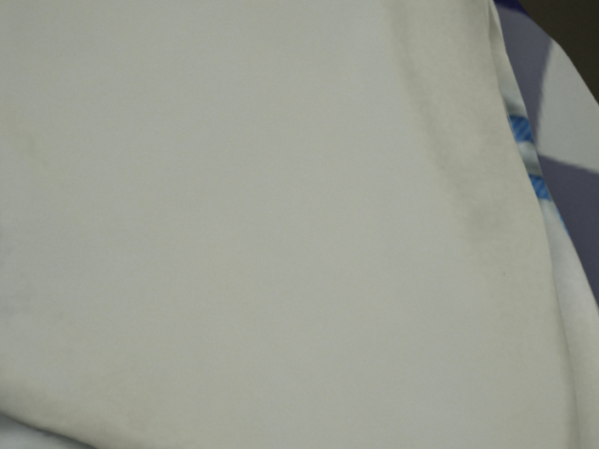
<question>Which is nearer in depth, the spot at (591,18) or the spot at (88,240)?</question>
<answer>the spot at (88,240)</answer>
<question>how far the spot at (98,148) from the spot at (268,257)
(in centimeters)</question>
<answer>4.5 cm</answer>
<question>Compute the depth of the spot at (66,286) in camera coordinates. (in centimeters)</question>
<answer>34.4 cm</answer>
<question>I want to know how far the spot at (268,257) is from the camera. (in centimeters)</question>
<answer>37.0 cm</answer>
